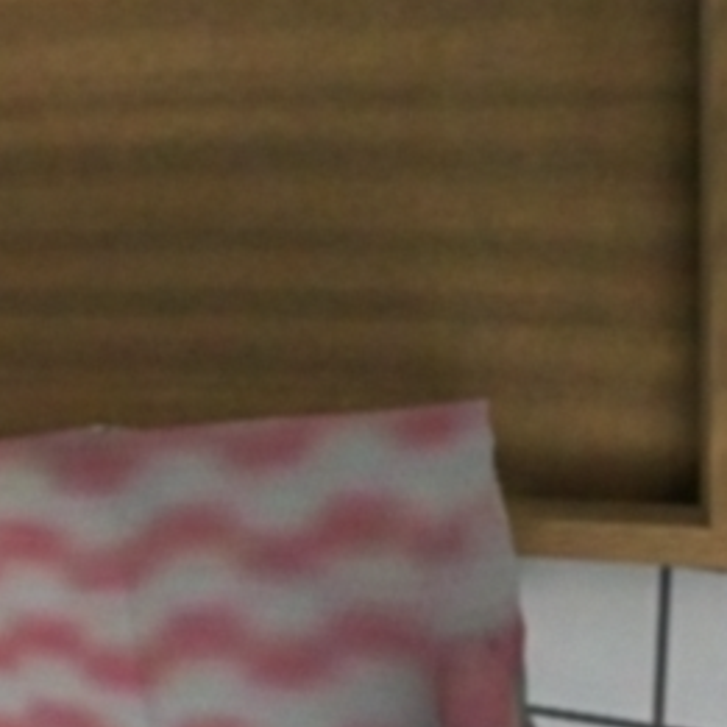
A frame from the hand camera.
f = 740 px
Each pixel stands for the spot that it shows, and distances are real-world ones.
Determine the distance from the spot at pixel <341, 207> to the spot at pixel <54, 330>.
Answer:
0.083 meters.
From where this photo was taken, how far away is the spot at pixel <54, 330>?
Answer:
0.210 meters.
For this image, determine the depth of the spot at pixel <424, 544>.
Answer:
0.098 meters.
If you stretched a string from the spot at pixel <213, 68> straight to the spot at pixel <224, 391>, how long would it be?
Answer:
0.082 meters.
Tell me the distance between the camera and the spot at pixel <341, 207>.
Answer:
0.182 meters.
